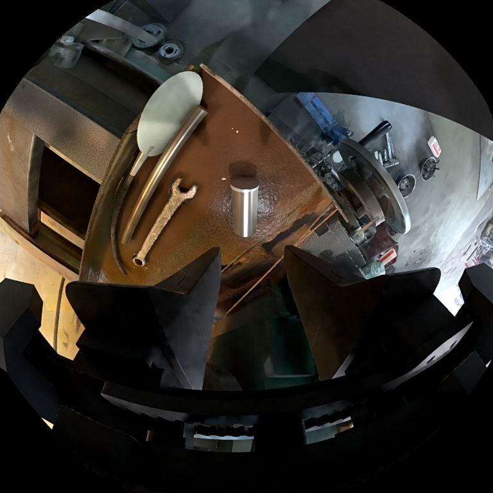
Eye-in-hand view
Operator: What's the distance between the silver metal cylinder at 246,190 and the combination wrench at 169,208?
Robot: 2.8 in.
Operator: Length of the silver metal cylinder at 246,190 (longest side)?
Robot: 1.9 in.
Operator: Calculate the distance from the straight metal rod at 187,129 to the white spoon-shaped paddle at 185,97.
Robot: 0.9 in.
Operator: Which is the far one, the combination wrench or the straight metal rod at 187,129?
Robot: The combination wrench.
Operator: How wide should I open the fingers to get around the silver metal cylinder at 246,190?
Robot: 0.8 in.
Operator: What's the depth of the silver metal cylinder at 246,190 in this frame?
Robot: 5.1 in.
